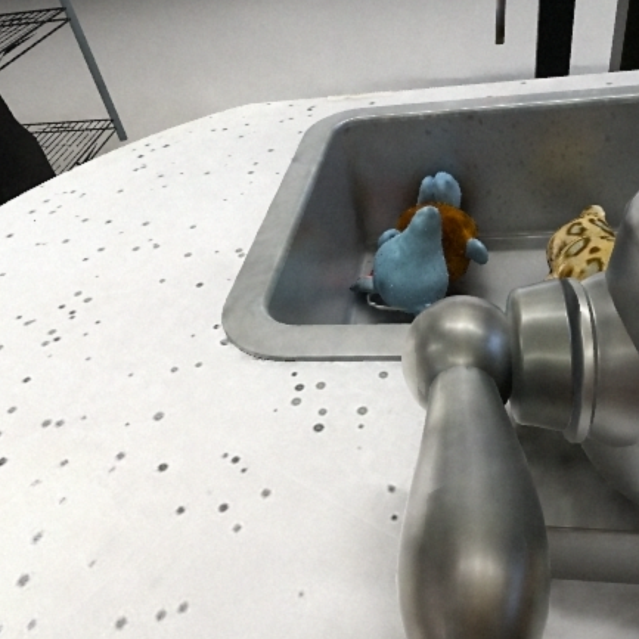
The distance from the camera to the plush toy at pixel (424, 250) is 27.1 centimetres.
Measured from the camera, the spot at pixel (50, 319) is 22.8 centimetres away.
The depth gap between the spot at pixel (543, 570) and the farther spot at pixel (419, 269) is 20.3 centimetres.
The distance from the camera to the tap lever at pixel (465, 595) is 6.5 centimetres.
The spot at pixel (199, 338) and the spot at pixel (340, 284) differ in depth, and the closer of them is the spot at pixel (199, 338).
